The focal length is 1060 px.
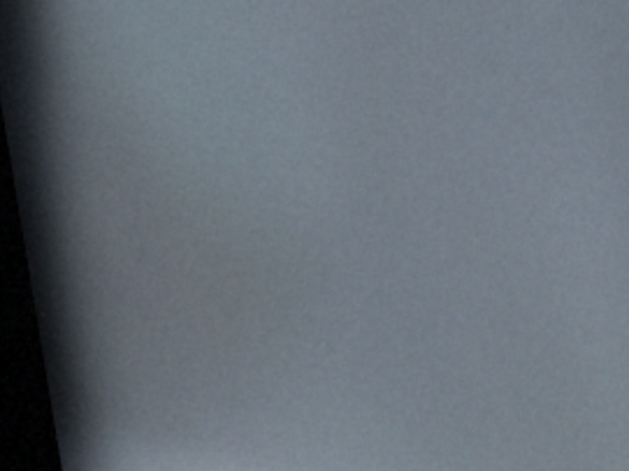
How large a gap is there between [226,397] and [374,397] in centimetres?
3.8

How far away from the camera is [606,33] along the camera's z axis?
13.1 centimetres

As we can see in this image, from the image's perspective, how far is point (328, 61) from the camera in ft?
0.54

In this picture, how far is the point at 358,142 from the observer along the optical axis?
16.5 cm

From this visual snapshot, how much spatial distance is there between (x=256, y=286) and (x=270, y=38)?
44 millimetres

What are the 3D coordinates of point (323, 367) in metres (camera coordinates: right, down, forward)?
(0.002, 0.022, 0.183)

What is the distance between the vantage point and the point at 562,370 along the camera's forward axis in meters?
0.15

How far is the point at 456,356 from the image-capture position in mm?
161

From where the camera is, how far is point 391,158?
16.1cm

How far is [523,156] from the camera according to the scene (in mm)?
144

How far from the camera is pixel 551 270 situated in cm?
14.6

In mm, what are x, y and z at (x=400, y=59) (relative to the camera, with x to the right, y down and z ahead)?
(13, -26, 155)

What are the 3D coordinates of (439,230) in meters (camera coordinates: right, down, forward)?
(0.019, -0.001, 0.158)

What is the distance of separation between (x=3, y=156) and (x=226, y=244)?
5.8 cm

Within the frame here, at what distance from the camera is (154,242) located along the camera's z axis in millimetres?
209
